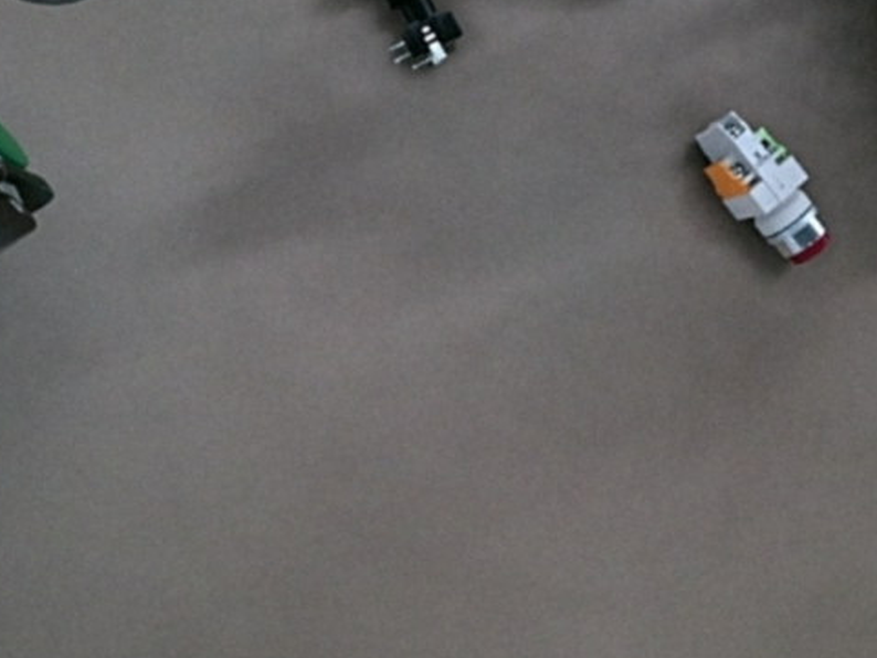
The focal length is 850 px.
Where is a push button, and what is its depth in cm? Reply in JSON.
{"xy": [781, 214], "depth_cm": 41.9}
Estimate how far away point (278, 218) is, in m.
0.411
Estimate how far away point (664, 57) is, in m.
0.448
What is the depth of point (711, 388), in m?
0.443
